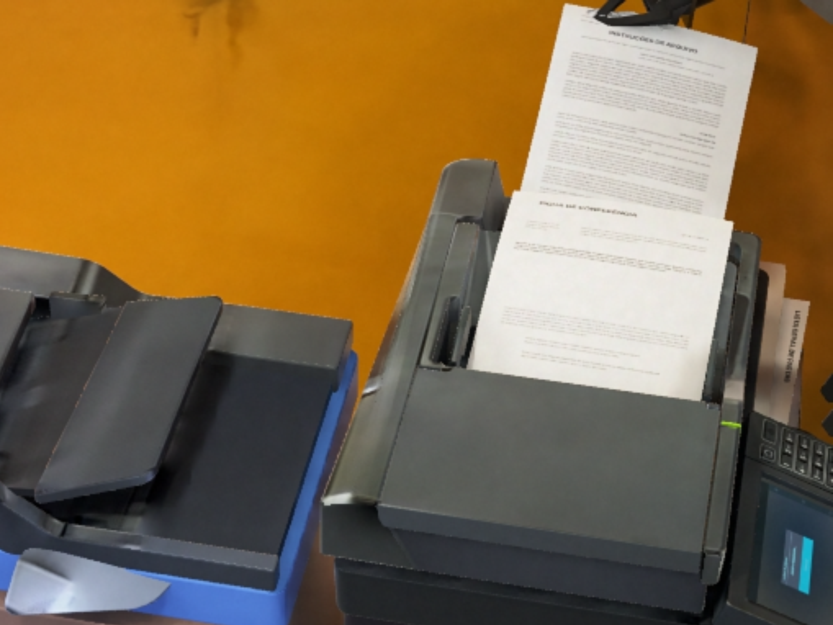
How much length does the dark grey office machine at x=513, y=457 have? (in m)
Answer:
0.26 m
